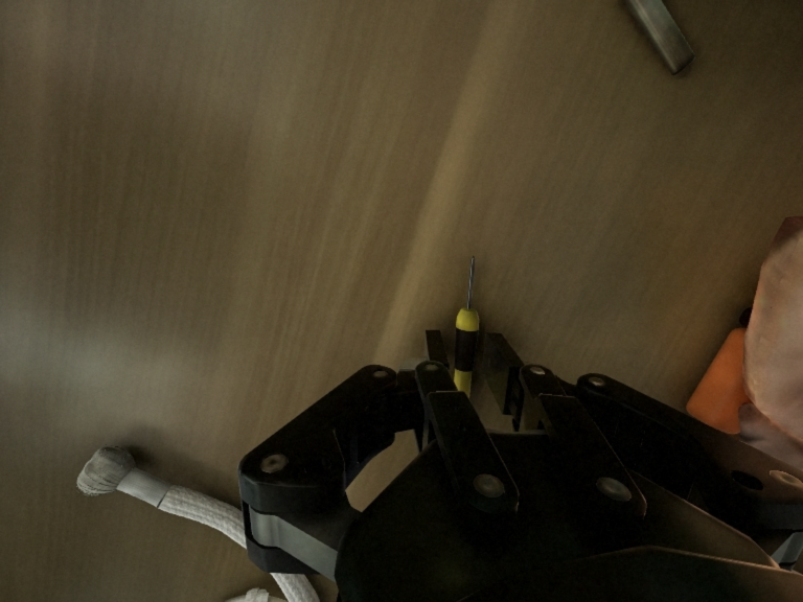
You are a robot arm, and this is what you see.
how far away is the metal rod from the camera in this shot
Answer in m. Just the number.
0.139
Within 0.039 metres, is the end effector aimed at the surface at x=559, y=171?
no
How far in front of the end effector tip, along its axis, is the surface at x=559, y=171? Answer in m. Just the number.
0.009
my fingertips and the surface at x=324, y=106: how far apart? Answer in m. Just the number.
0.126
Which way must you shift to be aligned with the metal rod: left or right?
right
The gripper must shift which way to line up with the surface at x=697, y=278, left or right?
right
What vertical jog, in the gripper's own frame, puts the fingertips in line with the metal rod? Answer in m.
0.132 up
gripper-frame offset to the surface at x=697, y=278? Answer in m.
0.116 right, then 0.034 up, then 0.009 forward
